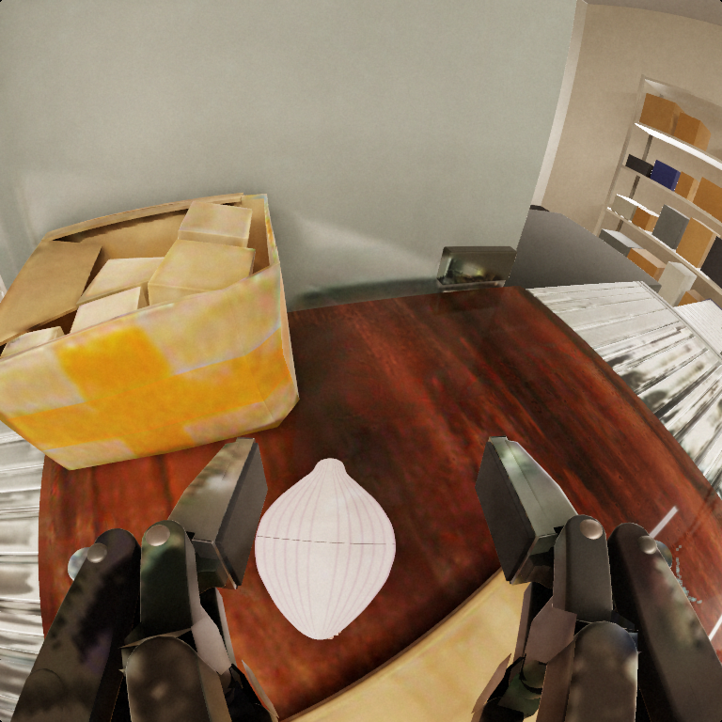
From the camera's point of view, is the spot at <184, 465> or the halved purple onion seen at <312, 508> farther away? the spot at <184, 465>
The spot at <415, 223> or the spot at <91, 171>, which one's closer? the spot at <91, 171>
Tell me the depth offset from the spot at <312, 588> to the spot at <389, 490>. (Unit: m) approximately 0.088 metres
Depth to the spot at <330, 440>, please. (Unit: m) approximately 0.264 metres
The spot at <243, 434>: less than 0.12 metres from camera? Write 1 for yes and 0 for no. 0
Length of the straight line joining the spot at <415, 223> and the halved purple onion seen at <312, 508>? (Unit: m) approximately 0.329 metres
